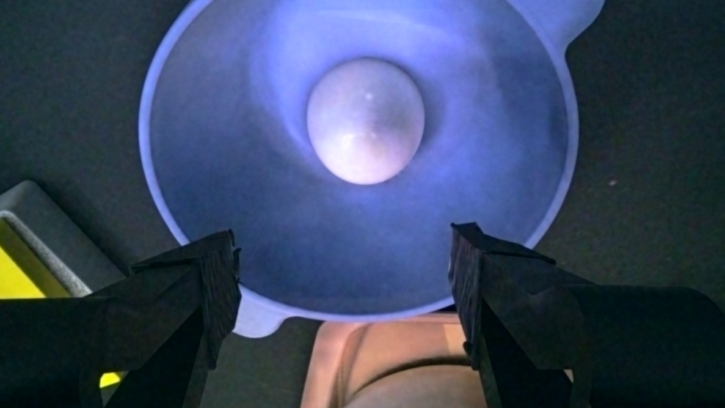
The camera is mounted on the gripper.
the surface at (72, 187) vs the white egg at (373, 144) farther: The surface at (72, 187).
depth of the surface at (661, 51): 23.8 centimeters.
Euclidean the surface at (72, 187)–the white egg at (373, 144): 12.2 centimeters.
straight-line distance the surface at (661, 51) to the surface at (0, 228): 22.9 centimeters.
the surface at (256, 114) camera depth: 24.8 centimeters.
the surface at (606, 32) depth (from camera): 23.5 centimeters.
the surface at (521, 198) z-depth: 22.8 centimeters.
